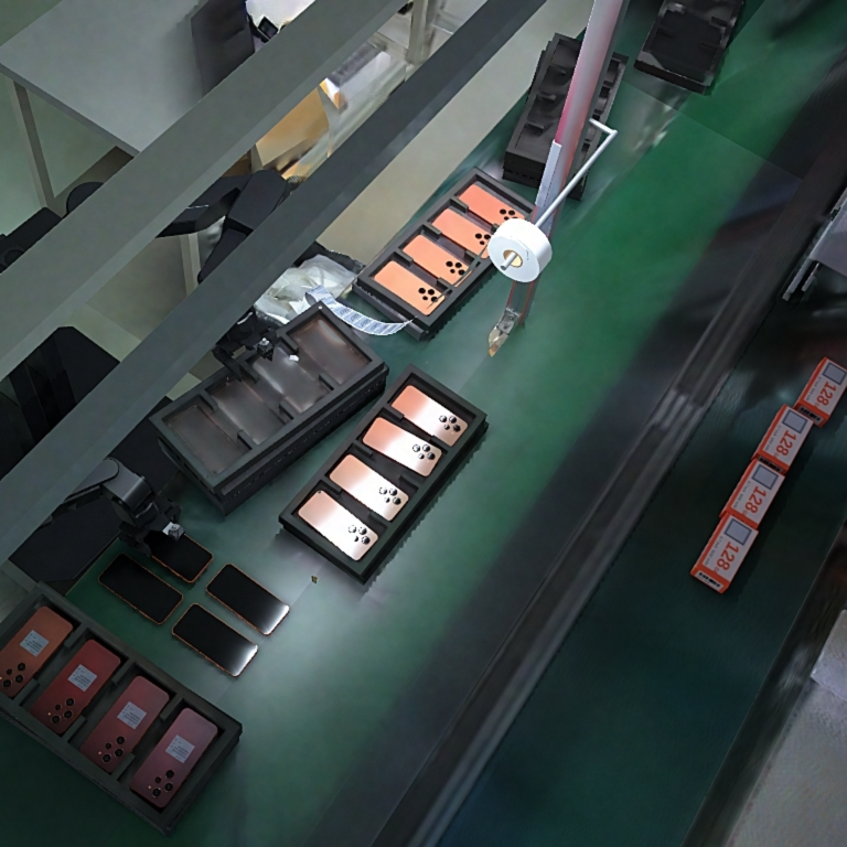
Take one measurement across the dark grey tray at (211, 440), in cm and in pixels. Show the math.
Physical size ≈ 48.7 cm
Edge pixels: (179, 457), (352, 330)
Size in the image = √((352 - 179)² + (457 - 330)²) = 215 px
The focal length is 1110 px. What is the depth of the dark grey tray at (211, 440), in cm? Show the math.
Distance = focal length × physical size / size in the image = 1110 × 48.7 / 215 = 251.4 cm
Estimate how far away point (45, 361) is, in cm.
261.4
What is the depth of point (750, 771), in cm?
227.6
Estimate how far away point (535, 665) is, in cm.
233.3
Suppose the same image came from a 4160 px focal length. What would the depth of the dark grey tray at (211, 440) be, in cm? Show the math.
Distance = focal length × physical size / size in the image = 4160 × 48.7 / 215 = 942.3 cm
